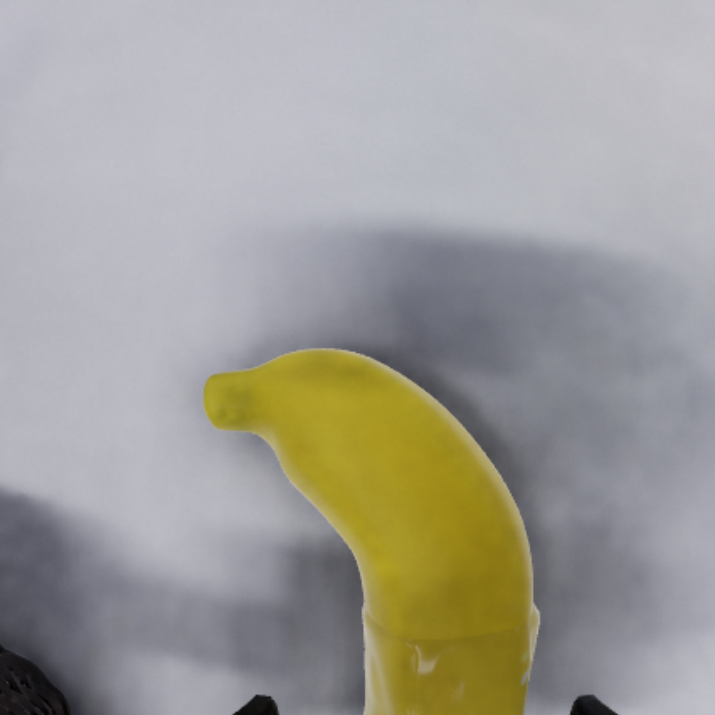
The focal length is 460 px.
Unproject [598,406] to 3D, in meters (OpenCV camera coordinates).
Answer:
(0.061, 0.011, 0.106)

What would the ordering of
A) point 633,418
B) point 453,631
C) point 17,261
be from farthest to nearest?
point 17,261 → point 633,418 → point 453,631

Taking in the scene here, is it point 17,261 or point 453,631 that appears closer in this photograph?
point 453,631

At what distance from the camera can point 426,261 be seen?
0.379ft

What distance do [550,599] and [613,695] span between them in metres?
0.040

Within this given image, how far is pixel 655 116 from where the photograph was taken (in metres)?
0.122

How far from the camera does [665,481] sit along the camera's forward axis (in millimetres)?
101

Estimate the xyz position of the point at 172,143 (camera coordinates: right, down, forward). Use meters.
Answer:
(-0.059, -0.067, 0.128)

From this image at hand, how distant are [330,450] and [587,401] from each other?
0.228ft

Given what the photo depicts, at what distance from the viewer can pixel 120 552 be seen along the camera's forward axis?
10.7 cm

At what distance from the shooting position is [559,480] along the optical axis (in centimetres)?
10.3

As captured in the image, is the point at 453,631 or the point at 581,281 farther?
the point at 581,281

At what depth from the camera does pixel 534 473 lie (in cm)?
10.4

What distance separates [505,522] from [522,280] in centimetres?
6.5

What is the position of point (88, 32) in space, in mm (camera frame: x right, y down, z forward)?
(-122, -144, 147)

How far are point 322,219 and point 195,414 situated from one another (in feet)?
0.195

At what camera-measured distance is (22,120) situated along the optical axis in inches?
5.49

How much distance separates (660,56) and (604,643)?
208mm

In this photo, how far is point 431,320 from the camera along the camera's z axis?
0.369ft

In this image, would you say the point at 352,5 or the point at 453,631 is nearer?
the point at 453,631

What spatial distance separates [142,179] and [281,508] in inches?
4.15

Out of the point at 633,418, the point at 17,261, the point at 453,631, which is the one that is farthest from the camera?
the point at 17,261

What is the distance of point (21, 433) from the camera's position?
0.115 metres
